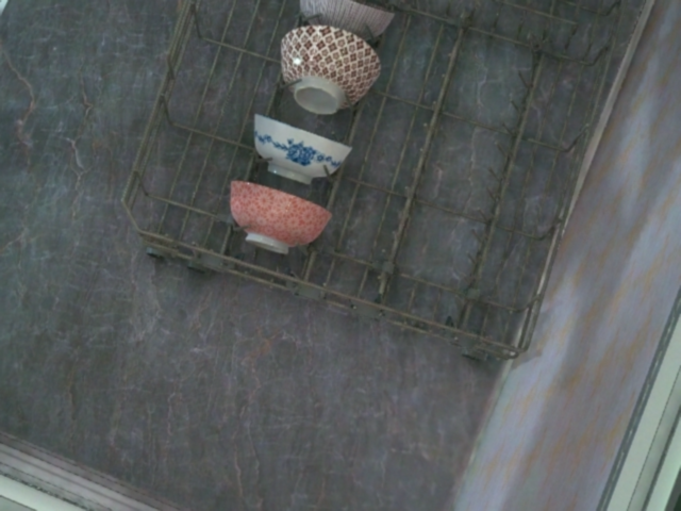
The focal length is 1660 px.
Could you estimate how far the grey wire dish rack @ x=165, y=249 is from the camera?
A. 6ft
B. 21ft
C. 11ft
D. 41ft
=> A
Guess how far the bowl @ x=338, y=68 is from the lens.
A. 6ft
B. 13ft
=> A
Give me the range from the camera to point x=133, y=126.
A. 6ft
B. 24ft
C. 12ft
D. 48ft
=> A
